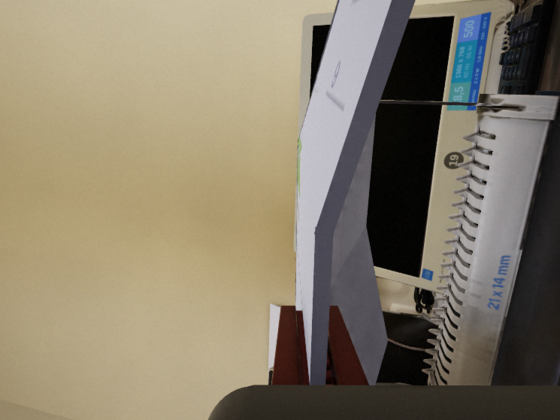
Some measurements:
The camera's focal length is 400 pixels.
In terms of distance to the camera, which is greater: the surface at 555,167 or the white printed paper near 322,144?
Answer:
the surface at 555,167
What's the camera's distance to the surface at 293,360?
Answer:
82 mm
Relative to the camera, is the surface at 420,58 nearer than the surface at 497,167?
Answer:
nope
Guess how far the surface at 455,337 is from the lens.
Answer:
432 mm
Depth of the surface at 387,191 from the viewer?
Answer:
683 mm
i need the depth for the surface at 431,200
Answer:
645 mm
Please compute the straight-line distance between the surface at 420,58 and the white printed paper near 322,144.
Answer:
607 mm
